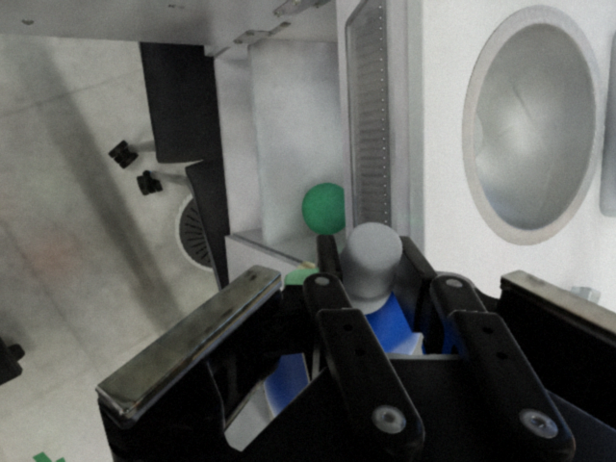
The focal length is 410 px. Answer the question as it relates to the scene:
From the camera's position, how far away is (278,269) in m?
0.46

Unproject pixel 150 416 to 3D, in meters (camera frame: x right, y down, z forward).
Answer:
(-0.029, 0.034, 0.074)

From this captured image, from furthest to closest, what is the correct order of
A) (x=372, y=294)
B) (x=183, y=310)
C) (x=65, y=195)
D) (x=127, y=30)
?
1. (x=183, y=310)
2. (x=65, y=195)
3. (x=127, y=30)
4. (x=372, y=294)

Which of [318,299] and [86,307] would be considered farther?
[86,307]

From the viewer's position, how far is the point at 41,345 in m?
0.94

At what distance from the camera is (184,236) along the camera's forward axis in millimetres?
1064

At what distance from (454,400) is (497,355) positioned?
0.57 inches

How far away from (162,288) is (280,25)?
815mm

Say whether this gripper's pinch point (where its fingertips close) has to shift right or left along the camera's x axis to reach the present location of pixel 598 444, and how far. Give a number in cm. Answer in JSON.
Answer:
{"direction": "right", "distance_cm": 3.1}

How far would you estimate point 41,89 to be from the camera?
86.2cm

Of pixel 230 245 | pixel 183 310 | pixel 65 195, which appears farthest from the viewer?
pixel 183 310

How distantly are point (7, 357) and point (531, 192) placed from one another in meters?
0.99

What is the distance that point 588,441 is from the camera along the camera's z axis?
3.07 inches

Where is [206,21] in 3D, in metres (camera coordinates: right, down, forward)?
(-0.089, -0.183, 0.358)

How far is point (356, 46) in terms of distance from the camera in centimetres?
28.6

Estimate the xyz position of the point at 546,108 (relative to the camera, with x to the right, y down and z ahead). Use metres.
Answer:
(0.198, -0.102, 0.356)

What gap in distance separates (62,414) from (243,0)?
106.7 centimetres

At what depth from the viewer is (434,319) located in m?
0.13

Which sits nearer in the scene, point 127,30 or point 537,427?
point 537,427

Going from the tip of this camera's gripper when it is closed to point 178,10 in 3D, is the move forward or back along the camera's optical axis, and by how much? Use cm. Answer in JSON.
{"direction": "forward", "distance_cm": 15.2}

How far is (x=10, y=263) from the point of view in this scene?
0.88 meters

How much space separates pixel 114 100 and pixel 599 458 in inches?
41.39

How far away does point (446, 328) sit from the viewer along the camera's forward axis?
11.0 cm

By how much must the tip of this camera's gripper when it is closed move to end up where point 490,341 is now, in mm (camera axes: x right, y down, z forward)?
(19, 14, -78)

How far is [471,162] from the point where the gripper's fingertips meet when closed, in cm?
13.9

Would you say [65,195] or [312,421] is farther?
[65,195]

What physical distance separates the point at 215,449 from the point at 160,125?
56.4 centimetres
